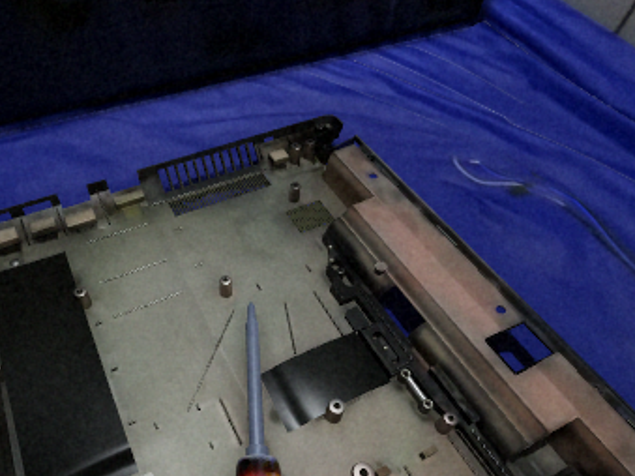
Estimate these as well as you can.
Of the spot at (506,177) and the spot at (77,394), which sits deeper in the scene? spot at (506,177)
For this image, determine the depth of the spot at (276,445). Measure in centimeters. 19.3
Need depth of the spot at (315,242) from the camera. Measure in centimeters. 27.1
